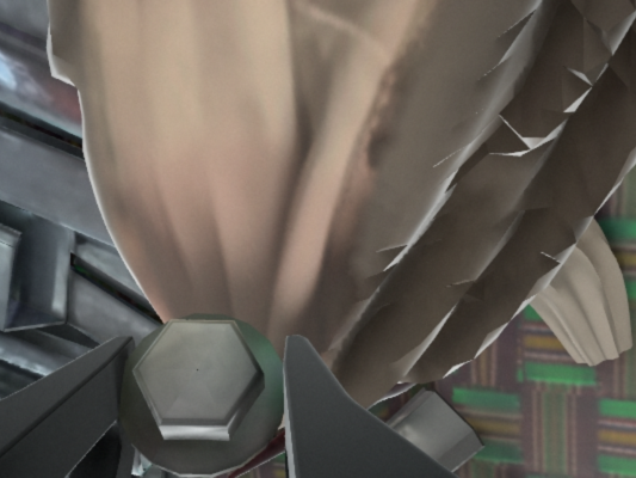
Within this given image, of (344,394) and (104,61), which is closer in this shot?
(344,394)

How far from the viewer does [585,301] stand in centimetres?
31.4

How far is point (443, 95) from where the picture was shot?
13.8cm

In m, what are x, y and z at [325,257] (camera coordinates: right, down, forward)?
(0.001, 0.004, 0.155)

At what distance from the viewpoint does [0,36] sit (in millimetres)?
327

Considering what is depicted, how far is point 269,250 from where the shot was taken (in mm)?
157

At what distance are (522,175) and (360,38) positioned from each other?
5.3cm

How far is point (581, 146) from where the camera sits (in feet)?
0.591

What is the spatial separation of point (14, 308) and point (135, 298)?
0.194 feet

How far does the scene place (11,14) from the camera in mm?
328

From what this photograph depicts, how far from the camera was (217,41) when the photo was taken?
5.70 inches

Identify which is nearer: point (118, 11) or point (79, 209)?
point (118, 11)

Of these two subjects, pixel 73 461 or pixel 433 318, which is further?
pixel 433 318

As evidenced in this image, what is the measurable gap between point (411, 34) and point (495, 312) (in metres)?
0.076

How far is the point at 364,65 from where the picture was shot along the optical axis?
139 millimetres

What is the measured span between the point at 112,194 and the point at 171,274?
0.066 ft

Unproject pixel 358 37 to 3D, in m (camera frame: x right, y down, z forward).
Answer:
(0.007, -0.034, 0.137)

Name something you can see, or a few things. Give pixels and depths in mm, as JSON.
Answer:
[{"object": "bracket", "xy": [49, 189], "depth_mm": 343}, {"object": "grey hex bolt", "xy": [199, 426], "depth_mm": 110}]
